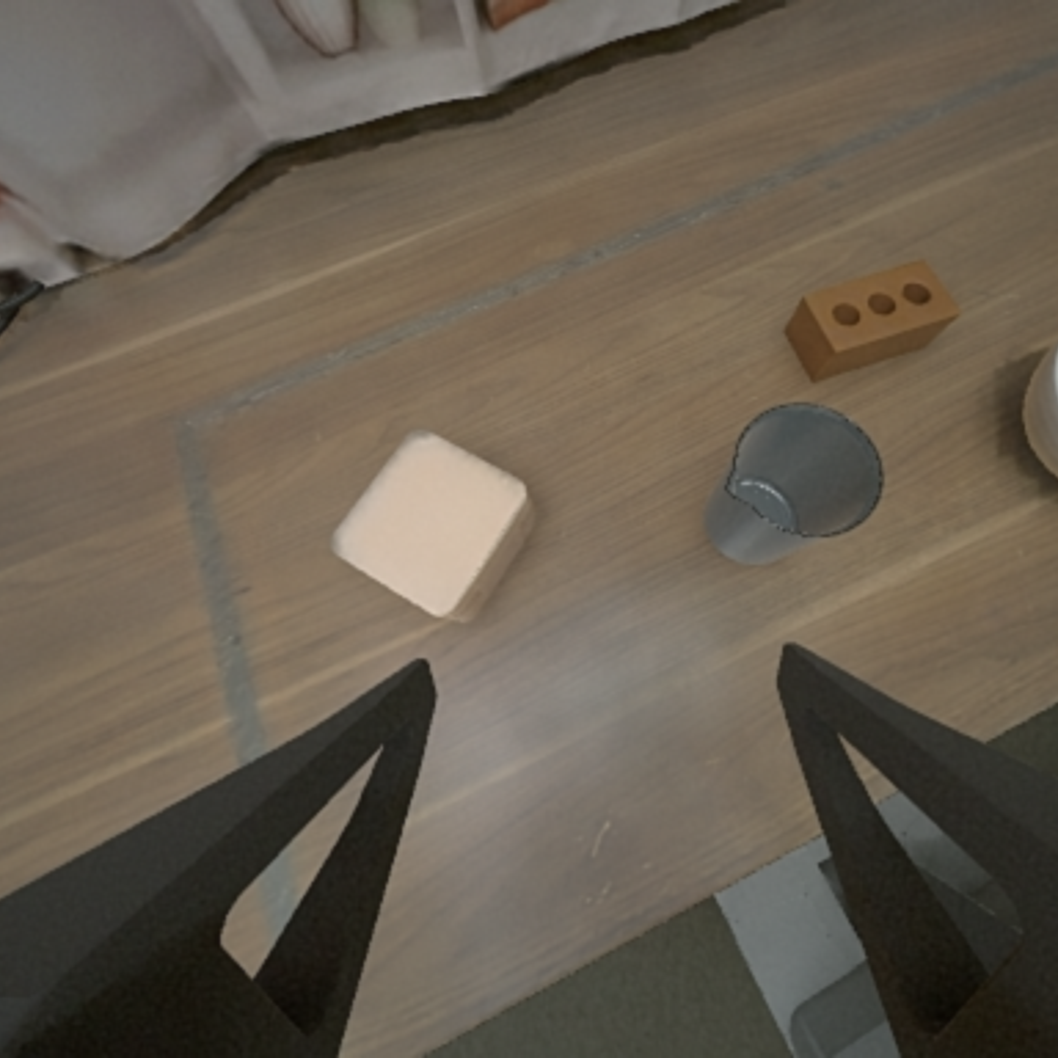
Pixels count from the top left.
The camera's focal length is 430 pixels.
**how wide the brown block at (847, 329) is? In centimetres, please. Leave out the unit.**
6.5

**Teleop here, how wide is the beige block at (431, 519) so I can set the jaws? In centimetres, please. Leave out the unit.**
10.2

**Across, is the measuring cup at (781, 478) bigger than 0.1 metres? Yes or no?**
no

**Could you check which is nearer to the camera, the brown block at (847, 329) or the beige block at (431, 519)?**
beige block

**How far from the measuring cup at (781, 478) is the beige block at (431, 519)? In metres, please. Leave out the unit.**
0.240

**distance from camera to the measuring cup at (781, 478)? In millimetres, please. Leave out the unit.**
307

